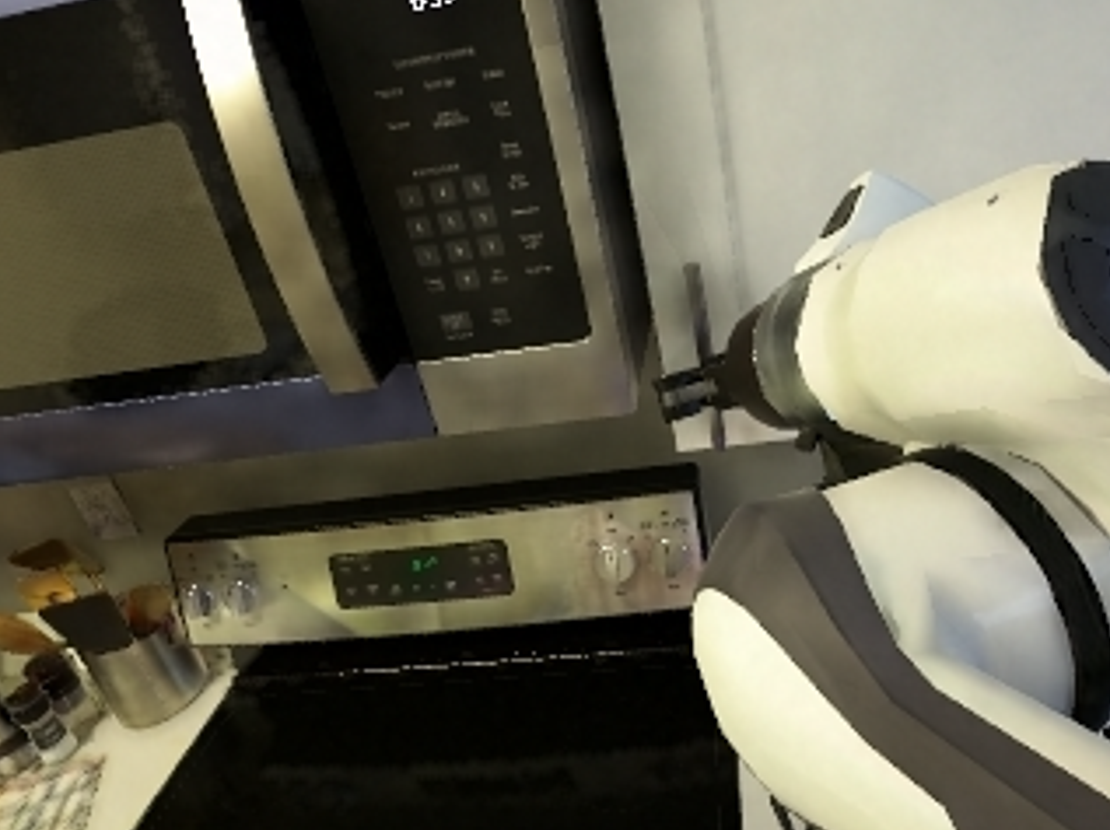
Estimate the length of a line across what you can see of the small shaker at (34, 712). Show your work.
Actual size ≈ 13.2 cm
Edges: (15, 686), (69, 759)
Size in the image = sqrt((69 - 15)^2 + (759 - 686)^2) = 91 px
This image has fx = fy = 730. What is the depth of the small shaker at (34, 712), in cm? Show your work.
Depth = focal length * actual size / size in the image = 730 * 13.2 / 91 = 105.9 cm
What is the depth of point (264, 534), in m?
0.977
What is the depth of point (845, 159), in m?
0.511
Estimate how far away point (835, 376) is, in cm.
28.9
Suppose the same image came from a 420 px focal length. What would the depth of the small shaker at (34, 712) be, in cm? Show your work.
Depth = focal length * actual size / size in the image = 420 * 13.2 / 91 = 60.9 cm
